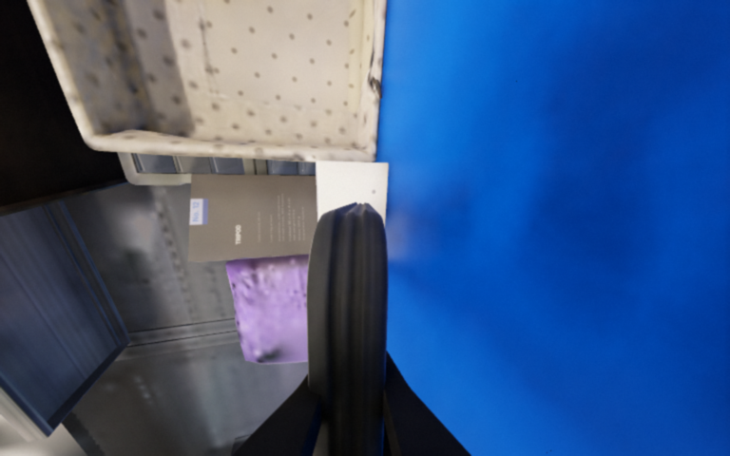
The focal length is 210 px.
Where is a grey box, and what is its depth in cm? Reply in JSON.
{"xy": [279, 207], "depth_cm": 35.1}
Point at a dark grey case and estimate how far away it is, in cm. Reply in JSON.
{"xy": [353, 237], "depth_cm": 6.2}
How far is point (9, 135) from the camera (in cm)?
26.0
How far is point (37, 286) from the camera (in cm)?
45.0
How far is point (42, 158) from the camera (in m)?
0.29
